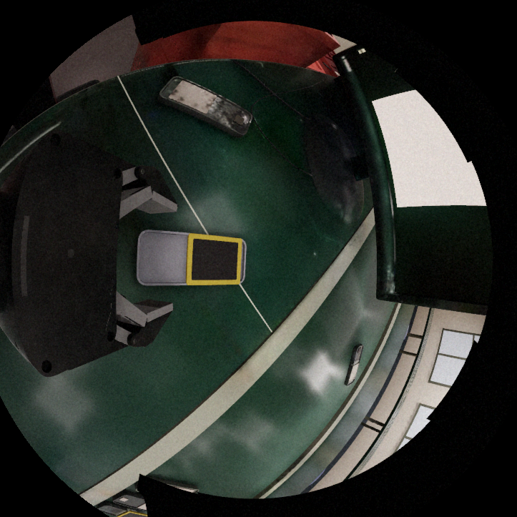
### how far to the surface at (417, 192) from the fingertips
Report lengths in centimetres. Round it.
34 centimetres

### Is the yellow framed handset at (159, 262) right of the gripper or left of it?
Left

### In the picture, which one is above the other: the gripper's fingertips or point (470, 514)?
The gripper's fingertips

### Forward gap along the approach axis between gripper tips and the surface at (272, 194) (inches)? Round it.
4 inches

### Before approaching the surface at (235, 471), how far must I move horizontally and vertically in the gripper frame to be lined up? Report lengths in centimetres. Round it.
3 centimetres right and 41 centimetres down

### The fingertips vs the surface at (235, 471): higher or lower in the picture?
Higher

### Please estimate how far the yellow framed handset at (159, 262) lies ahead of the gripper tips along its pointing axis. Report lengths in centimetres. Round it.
1 centimetre

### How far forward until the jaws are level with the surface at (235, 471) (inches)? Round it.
3 inches

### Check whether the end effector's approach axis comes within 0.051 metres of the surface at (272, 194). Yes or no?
No

